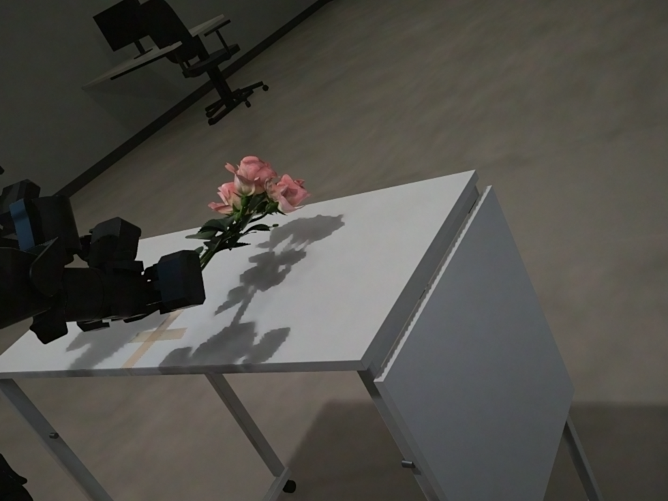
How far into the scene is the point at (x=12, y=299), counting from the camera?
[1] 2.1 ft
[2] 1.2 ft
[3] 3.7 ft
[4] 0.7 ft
[1] 2.1 ft

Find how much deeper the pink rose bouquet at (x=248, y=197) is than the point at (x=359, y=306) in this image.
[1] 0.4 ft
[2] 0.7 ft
[2] 0.7 ft

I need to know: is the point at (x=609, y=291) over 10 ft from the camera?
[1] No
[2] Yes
[1] No

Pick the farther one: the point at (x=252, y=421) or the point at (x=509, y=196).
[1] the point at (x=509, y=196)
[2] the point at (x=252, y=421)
[1] the point at (x=509, y=196)

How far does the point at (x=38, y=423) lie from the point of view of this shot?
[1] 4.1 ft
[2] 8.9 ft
[1] 4.1 ft

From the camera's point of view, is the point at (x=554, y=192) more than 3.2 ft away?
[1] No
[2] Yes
[2] Yes

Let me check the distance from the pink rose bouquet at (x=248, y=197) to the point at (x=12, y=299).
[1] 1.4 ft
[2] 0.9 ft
[1] 1.4 ft

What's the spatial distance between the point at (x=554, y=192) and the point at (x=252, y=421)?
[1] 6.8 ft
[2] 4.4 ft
[2] 4.4 ft

